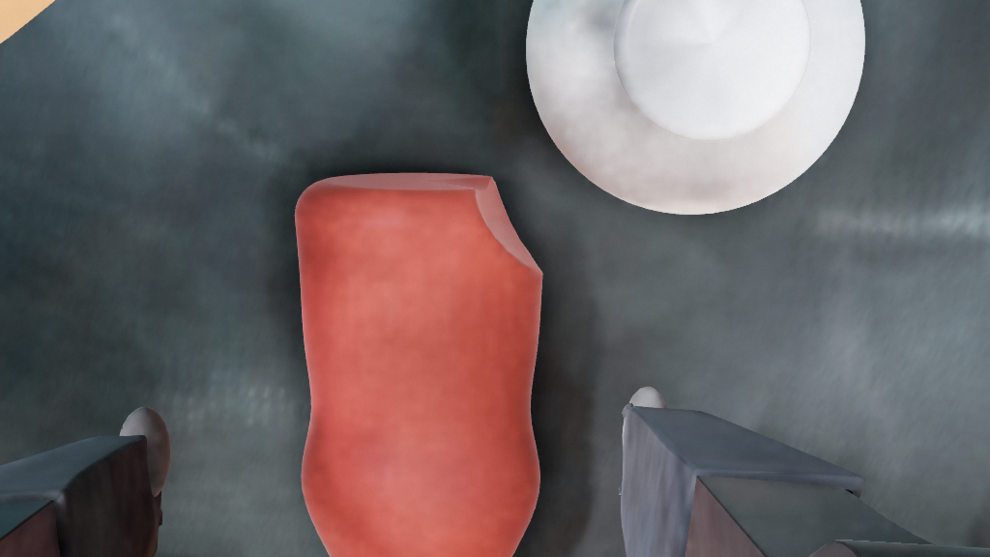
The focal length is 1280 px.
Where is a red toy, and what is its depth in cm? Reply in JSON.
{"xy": [382, 457], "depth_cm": 15.4}
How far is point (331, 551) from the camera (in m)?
0.163
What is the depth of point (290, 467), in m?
0.185
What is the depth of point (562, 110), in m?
0.134
